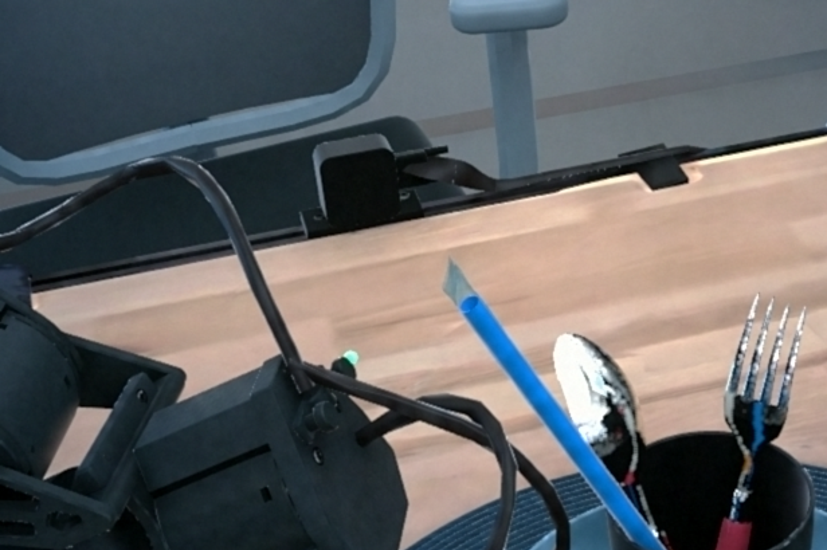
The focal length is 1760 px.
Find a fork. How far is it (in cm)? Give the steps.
Pixel: (733, 535)
Opposite edges: (727, 425), (779, 435)
Apparent size = √((779 − 727)² + (435 − 425)²) = 53 px
Real size ≈ 2.1 cm
Depth = focal length × real size ÷ apparent size = 1760 × 2.1 ÷ 53 = 69.7 cm
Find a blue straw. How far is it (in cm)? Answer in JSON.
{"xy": [620, 506], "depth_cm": 61.5}
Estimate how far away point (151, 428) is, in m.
0.562
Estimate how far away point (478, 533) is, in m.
0.840
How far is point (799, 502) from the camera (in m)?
0.661
